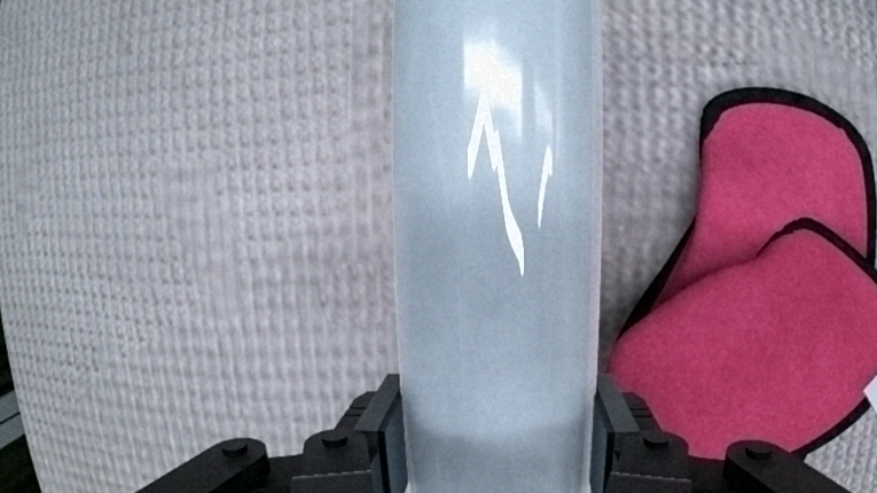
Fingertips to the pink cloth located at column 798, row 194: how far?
~168 mm
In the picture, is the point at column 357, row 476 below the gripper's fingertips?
yes
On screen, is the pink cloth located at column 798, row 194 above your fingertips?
yes
